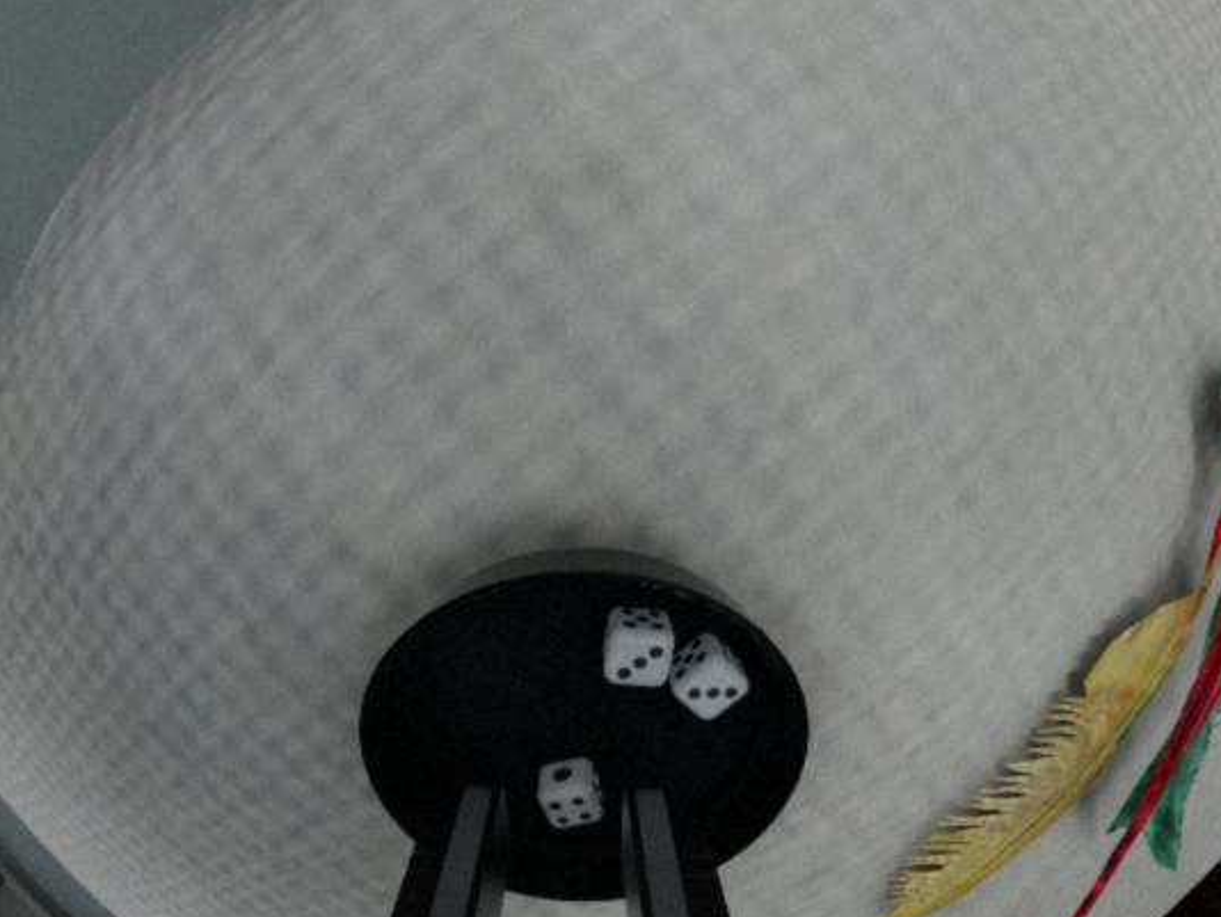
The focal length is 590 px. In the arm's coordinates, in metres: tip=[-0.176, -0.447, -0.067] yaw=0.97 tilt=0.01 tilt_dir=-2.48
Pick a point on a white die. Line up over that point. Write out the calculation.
White die: pixel (705, 675)
Going straight down, the gripper lands at: (565, 808)
Gap right in the image ~ 0.024 m
Gap up in the image ~ 0.032 m
Image right, in the arm's axes = (cos(yaw), sin(yaw)) = (cos(0.97), sin(0.97)) = (0.565, 0.825)
Image up, in the arm's axes = (-sin(yaw), cos(yaw)) = (-0.825, 0.565)
Move = gap right * image right + gap up * image up = 0.024 * (0.565, 0.825) + 0.032 * (-0.825, 0.565) = (-0.013, 0.038) m
New position = tip + move = (-0.176, -0.447) + (-0.013, 0.038) = (-0.189, -0.409) m
Length of the move = sqrt((-0.013)**2 + 0.038**2) = 0.040 m
Already lined up (within 0.02 m)? 0.040 >= 0.02, so no
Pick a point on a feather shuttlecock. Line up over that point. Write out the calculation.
Feather shuttlecock: pixel (1123, 666)
Going straight down, the gripper lands at: (565, 808)
Gap right in the image ~ 0.151 m
Gap up in the image ~ 0.008 m
Image right, in the arm's axes = (cos(yaw), sin(yaw)) = (cos(0.97), sin(0.97)) = (0.565, 0.825)
Image up, in the arm's axes = (-sin(yaw), cos(yaw)) = (-0.825, 0.565)
Move = gap right * image right + gap up * image up = 0.151 * (0.565, 0.825) + 0.008 * (-0.825, 0.565) = (0.079, 0.129) m
New position = tip + move = (-0.176, -0.447) + (0.079, 0.129) = (-0.097, -0.318) m
Length of the move = sqrt(0.079**2 + 0.129**2) = 0.151 m
Already lined up (within 0.02 m)? 0.151 >= 0.02, so no
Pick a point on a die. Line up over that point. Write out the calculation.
Die: pixel (563, 796)
Going straight down, the gripper lands at: (565, 808)
Gap right in the image ~ -0.001 m
Gap up in the image ~ 0.003 m
Image right, in the arm's axes = (cos(yaw), sin(yaw)) = (cos(0.97), sin(0.97)) = (0.565, 0.825)
Image up, in the arm's axes = (-sin(yaw), cos(yaw)) = (-0.825, 0.565)
Move = gap right * image right + gap up * image up = -0.001 * (0.565, 0.825) + 0.003 * (-0.825, 0.565) = (-0.003, 0.001) m
New position = tip + move = (-0.176, -0.447) + (-0.003, 0.001) = (-0.179, -0.446) m
Length of the move = sqrt((-0.003)**2 + 0.001**2) = 0.003 m
Already lined up (within 0.02 m)? 0.003 < 0.02, so yes
